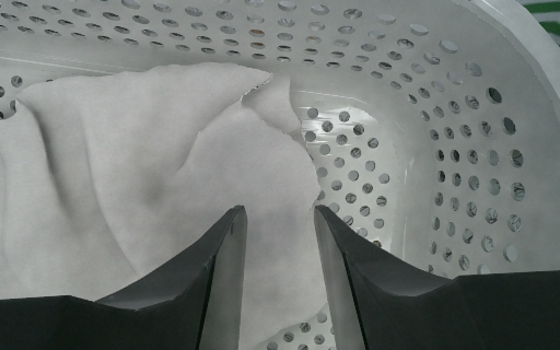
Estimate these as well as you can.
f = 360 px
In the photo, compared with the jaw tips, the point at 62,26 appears higher.
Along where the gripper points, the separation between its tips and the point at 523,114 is 0.014 m.
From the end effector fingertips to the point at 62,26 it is 0.130 m.
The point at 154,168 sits 0.084 m from the gripper's fingertips.
